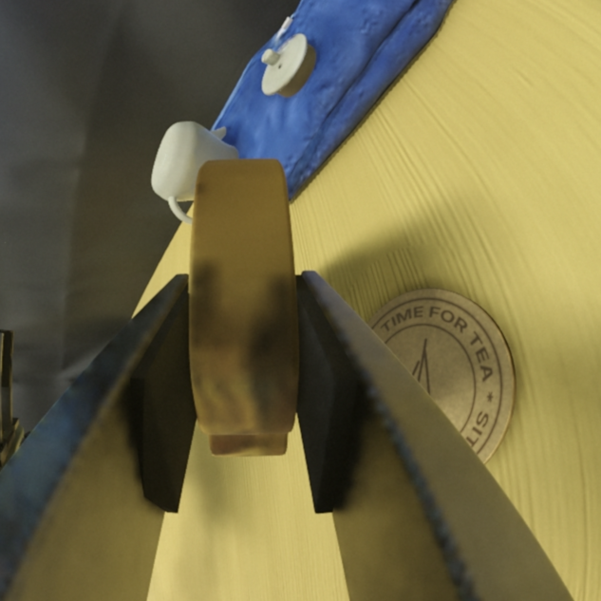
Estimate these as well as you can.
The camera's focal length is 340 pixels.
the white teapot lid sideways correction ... Right by 0.027 m
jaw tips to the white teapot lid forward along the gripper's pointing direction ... 0.181 m
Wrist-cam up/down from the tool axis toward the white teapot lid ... Up
